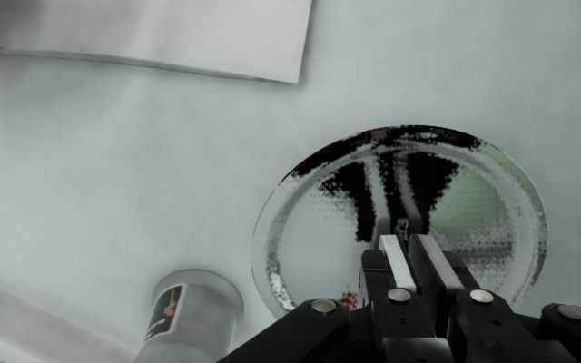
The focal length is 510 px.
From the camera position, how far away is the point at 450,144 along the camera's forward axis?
0.500ft

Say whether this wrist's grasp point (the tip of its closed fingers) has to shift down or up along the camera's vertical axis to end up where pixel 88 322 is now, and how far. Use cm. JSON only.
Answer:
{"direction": "down", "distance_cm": 4.4}

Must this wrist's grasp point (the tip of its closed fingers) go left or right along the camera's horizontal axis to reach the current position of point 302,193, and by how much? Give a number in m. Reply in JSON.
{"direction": "left", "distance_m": 0.033}

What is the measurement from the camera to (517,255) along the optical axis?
0.174 metres

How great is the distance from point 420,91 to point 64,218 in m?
0.164

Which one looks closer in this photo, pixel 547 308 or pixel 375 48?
pixel 547 308

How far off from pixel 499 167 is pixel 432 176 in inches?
0.79

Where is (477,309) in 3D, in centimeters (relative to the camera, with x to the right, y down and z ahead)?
(4.3, 3.0, 11.7)

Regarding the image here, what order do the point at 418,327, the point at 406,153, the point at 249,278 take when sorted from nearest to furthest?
the point at 418,327
the point at 406,153
the point at 249,278

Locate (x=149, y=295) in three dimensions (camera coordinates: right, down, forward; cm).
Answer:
(-6.9, 5.6, 24.8)

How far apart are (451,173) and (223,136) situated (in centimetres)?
9.4

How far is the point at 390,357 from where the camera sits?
93mm

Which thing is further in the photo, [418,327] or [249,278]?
[249,278]

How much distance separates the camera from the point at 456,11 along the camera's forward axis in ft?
0.605

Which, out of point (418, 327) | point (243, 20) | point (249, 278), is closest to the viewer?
point (418, 327)

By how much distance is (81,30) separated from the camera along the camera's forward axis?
186 mm

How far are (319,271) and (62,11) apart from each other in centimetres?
13.1

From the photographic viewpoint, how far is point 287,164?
0.703 feet

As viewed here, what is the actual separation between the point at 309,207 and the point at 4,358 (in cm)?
17.0

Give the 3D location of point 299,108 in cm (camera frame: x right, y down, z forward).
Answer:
(0.3, -2.9, 20.3)

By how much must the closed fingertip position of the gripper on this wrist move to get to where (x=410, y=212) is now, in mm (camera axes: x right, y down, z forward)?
(2, -17, -2)

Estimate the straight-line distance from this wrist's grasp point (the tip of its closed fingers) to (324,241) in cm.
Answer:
2.6

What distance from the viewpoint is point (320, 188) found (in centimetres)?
16.3

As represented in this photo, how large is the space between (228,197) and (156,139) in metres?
0.039

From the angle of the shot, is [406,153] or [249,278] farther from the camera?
[249,278]

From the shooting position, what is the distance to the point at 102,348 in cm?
25.7

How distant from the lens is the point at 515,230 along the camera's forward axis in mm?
170
